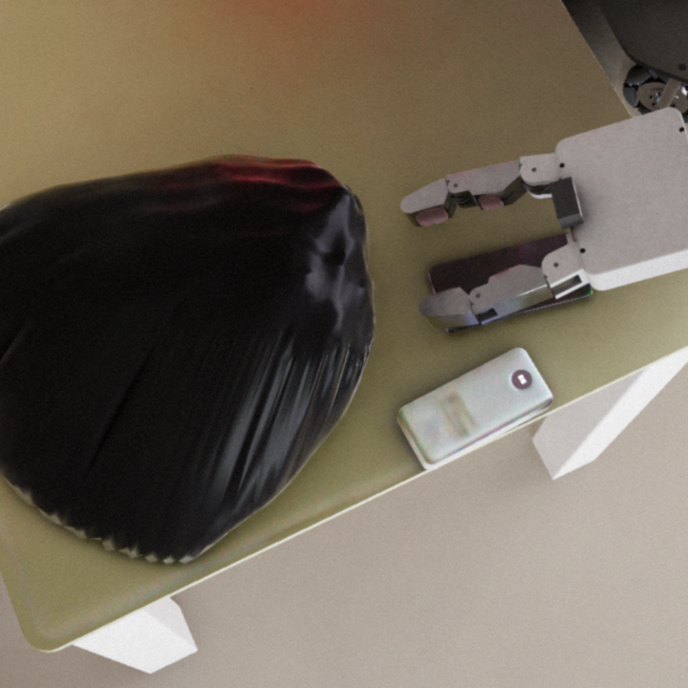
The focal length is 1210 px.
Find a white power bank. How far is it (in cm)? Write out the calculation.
Pixel: (433, 432)
Edge pixels: (409, 443), (539, 373)
Apparent size = √((539 - 409)² + (443 - 373)²) = 148 px
True size ≈ 15.1 cm
Distance from the camera = focal length × true size / apparent size = 1210 × 15.1 / 148 = 123.5 cm
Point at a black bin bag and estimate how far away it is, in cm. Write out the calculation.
Pixel: (237, 284)
Edge pixels: (133, 172), (203, 552)
Apparent size = √((203 - 133)² + (552 - 172)²) = 386 px
True size ≈ 36.3 cm
Distance from the camera = focal length × true size / apparent size = 1210 × 36.3 / 386 = 113.8 cm
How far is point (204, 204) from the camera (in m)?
1.09
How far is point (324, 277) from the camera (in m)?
1.07
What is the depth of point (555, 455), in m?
1.90
